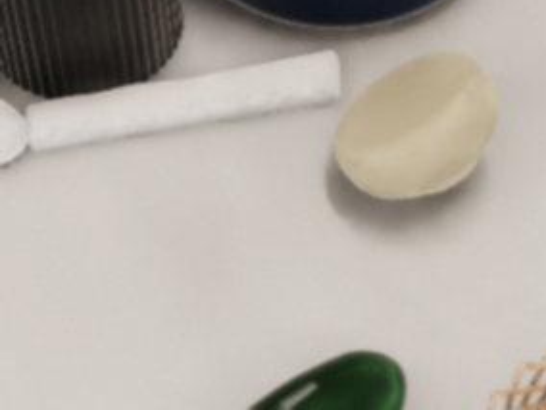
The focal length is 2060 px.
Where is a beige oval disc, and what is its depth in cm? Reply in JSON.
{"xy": [395, 133], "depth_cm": 91.4}
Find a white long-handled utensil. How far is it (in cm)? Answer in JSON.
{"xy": [298, 81], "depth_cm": 98.4}
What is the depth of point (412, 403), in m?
0.884
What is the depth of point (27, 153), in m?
0.963
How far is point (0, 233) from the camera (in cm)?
93.3
